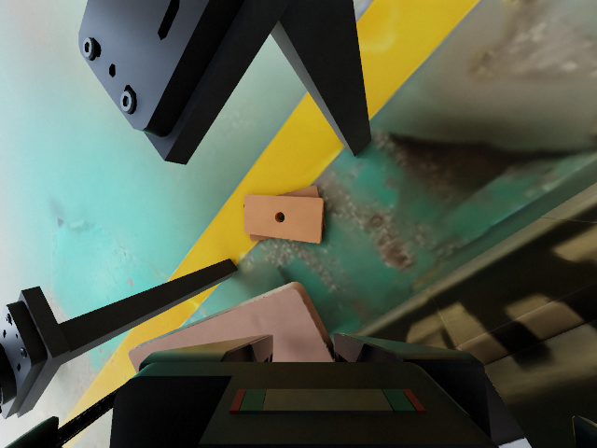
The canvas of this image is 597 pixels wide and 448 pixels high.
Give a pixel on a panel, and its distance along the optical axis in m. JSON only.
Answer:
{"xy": [303, 215], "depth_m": 0.436}

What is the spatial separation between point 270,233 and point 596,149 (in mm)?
545

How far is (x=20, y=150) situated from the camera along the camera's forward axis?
104.2cm

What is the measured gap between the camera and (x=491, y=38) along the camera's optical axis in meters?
0.30

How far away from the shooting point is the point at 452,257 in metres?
0.35

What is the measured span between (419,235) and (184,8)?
416mm

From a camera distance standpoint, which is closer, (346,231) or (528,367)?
(528,367)

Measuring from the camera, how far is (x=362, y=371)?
0.143 feet

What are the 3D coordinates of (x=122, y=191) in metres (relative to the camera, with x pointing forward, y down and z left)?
(0.723, -0.120, 0.653)

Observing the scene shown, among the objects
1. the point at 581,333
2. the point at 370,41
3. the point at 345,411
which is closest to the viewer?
the point at 345,411

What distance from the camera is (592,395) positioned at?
9.4 centimetres

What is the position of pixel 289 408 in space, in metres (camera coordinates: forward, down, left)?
(0.033, 0.031, 0.002)

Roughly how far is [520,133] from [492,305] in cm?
31.6

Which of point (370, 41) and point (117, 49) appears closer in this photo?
point (117, 49)

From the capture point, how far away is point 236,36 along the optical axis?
75 mm

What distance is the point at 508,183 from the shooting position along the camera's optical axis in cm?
31.4

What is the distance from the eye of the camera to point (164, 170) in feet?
2.04

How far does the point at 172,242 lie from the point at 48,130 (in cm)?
91.6
